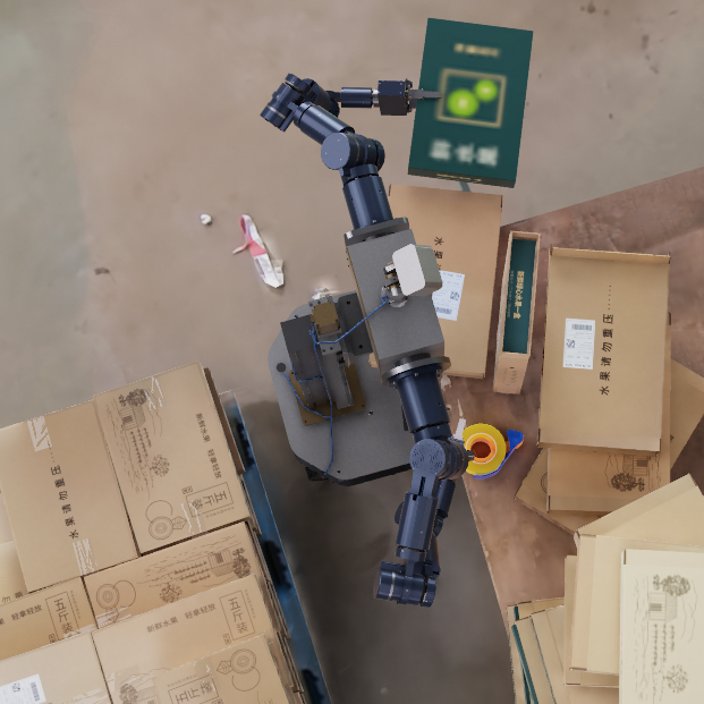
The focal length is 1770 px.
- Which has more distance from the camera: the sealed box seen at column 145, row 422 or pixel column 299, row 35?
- pixel column 299, row 35
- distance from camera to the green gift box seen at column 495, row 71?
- 486cm
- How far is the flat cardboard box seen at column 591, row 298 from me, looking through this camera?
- 461cm
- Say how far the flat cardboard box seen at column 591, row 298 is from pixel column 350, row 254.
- 72cm
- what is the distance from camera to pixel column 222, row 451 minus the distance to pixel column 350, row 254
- 74cm
